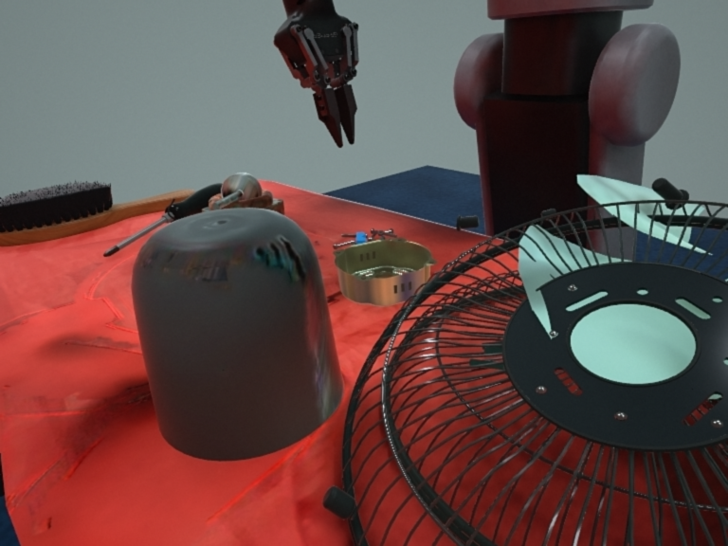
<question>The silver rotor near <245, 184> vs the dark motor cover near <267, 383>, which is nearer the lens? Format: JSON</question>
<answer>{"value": "dark motor cover"}</answer>
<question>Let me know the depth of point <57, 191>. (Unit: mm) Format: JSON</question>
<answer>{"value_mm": 613}</answer>
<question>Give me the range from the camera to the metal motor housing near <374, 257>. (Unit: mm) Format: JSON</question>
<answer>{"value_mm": 462}</answer>
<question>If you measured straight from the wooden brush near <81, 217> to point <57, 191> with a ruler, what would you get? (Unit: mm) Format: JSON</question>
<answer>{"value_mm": 40}</answer>
